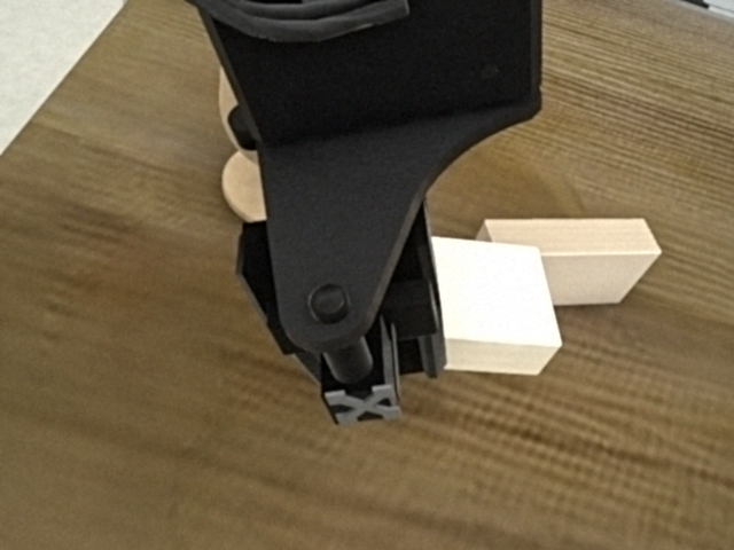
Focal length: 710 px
Between pixel <574, 332> and pixel <276, 228>, which is further from where the shot was taken?
Options: pixel <276, 228> | pixel <574, 332>
=> pixel <574, 332>
Need depth of pixel <434, 470> from the camera.
Options: 66 mm | 203 mm | 116 mm | 37 mm
=> 203 mm
Do you think pixel <169, 507> or pixel <317, 213> is closer to the camera?
Options: pixel <317, 213> | pixel <169, 507>
=> pixel <317, 213>
What's the depth to pixel <570, 497>?
Options: 207 mm | 96 mm
=> 207 mm
How far from the camera would you say pixel <305, 151> is?
Options: 53 mm | 36 mm | 113 mm | 78 mm
=> 113 mm
What's the straight distance from pixel <317, 213> over to pixel <570, 497>?
Options: 1159 mm | 288 mm | 144 mm | 578 mm
=> 144 mm
